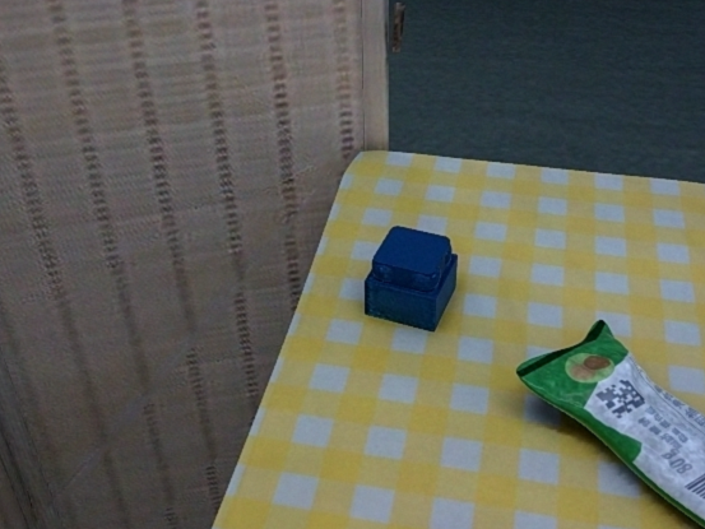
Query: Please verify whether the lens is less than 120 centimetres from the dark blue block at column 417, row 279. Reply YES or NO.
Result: YES
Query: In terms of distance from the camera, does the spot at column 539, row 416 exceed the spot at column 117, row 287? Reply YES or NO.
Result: NO
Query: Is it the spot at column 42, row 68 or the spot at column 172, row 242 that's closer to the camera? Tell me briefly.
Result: The spot at column 42, row 68 is closer to the camera.
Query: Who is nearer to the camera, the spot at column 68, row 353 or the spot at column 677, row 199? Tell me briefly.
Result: That would be the spot at column 677, row 199.
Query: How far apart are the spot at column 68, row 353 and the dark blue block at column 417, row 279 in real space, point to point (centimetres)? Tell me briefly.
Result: About 55.2 centimetres.
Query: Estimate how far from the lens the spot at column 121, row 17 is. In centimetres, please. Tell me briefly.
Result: 87.3 centimetres from the camera.
